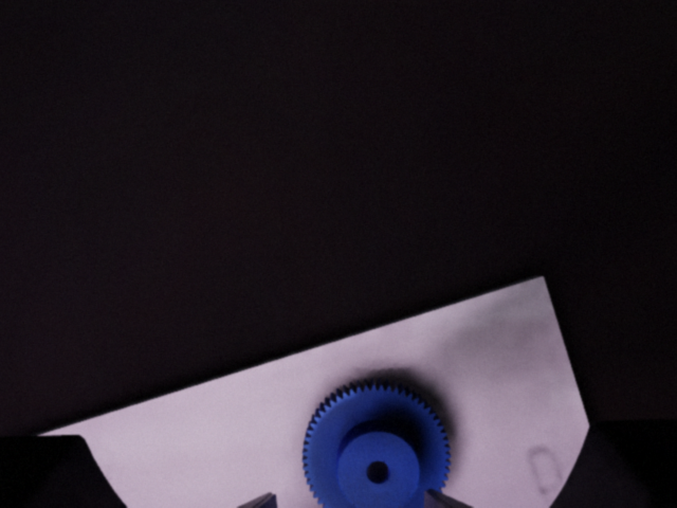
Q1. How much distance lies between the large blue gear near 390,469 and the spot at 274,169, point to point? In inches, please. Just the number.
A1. 5.3

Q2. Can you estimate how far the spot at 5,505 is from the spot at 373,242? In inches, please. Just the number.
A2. 6.6

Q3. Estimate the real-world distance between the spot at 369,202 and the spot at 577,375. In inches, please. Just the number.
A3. 4.8

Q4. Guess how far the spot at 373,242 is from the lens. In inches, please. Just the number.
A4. 7.9

